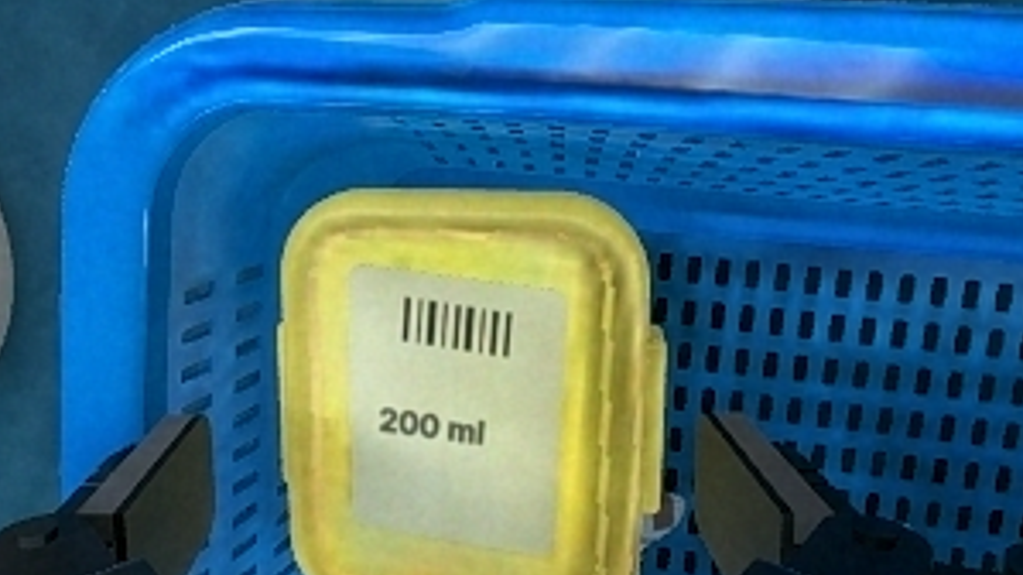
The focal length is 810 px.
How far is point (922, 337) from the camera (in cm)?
21.0
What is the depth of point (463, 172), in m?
0.219
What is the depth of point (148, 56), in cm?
13.5
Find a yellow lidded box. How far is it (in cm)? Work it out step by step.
Pixel: (432, 480)
Opposite edges: (281, 402), (663, 416)
Apparent size = √((663 − 281)² + (416 − 402)²) = 382 px
Actual size ≈ 7.7 cm
Distance from the camera = focal length × actual size / apparent size = 810 × 7.7 / 382 = 16.3 cm
